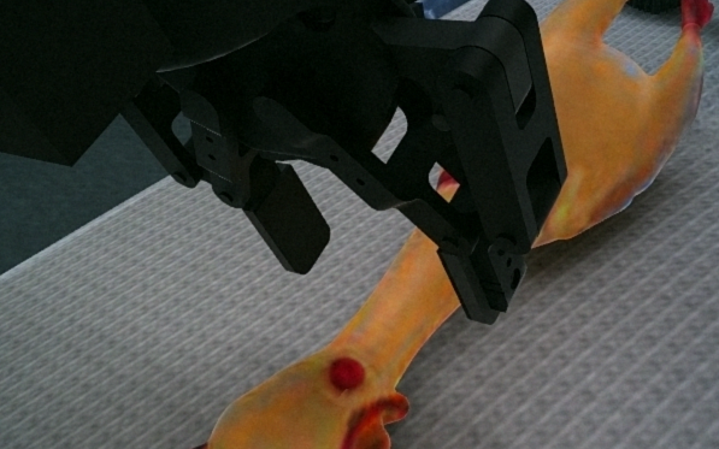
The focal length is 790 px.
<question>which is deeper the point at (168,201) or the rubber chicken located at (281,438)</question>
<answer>point at (168,201)</answer>
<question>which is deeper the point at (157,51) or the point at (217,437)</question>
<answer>point at (217,437)</answer>
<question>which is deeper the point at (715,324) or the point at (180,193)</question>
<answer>point at (180,193)</answer>
